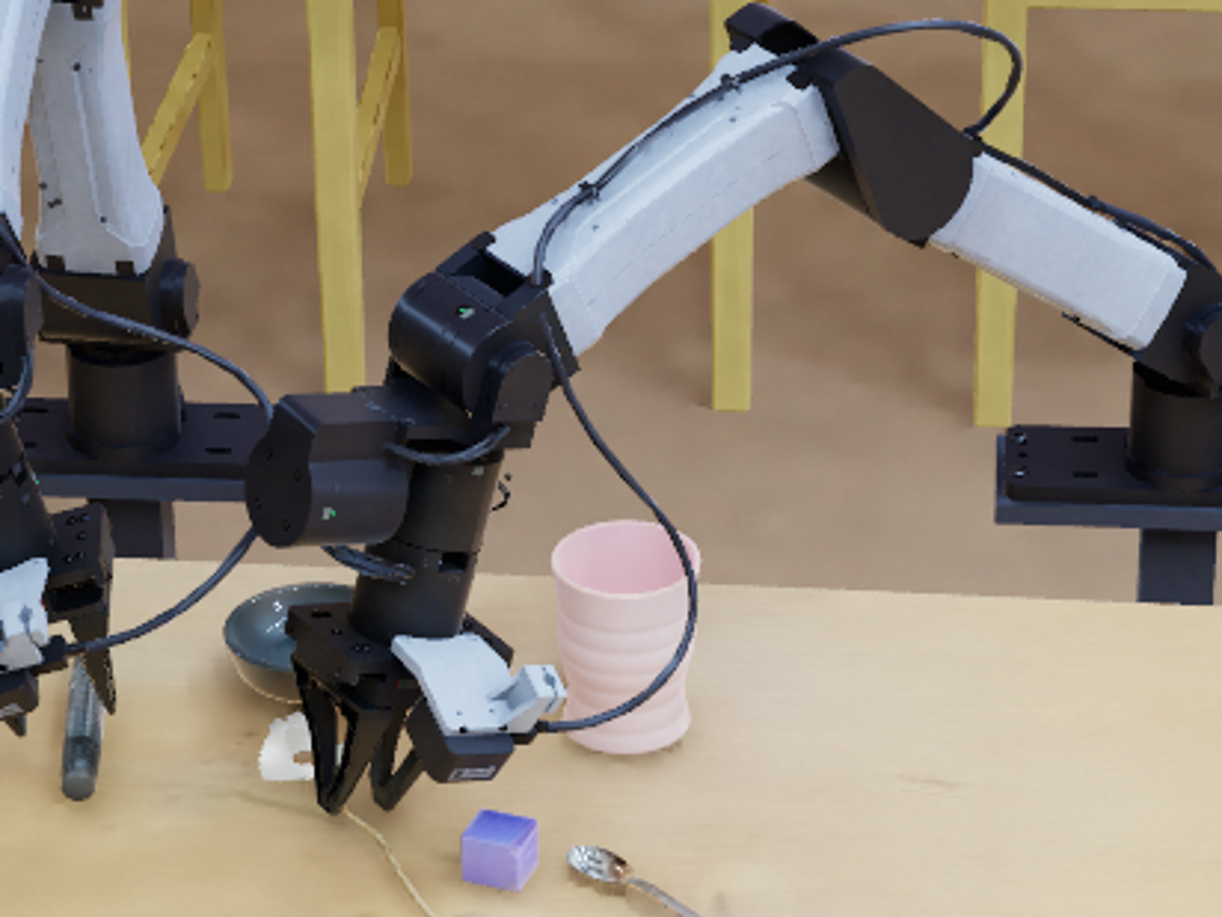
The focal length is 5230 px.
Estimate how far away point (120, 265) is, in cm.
284.7
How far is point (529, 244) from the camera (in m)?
2.574
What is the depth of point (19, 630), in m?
2.550
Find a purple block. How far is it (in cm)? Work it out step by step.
Location: (508, 847)
Endpoints: (459, 842), (536, 857)
Apparent size = sqrt((536 - 459)^2 + (857 - 842)^2) = 78 px
Physical size: about 4.0 cm
Depth = focal length * physical size / apparent size = 5230 * 4.0 / 78 = 268.2 cm
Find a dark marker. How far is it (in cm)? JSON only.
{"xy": [81, 761], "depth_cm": 268.6}
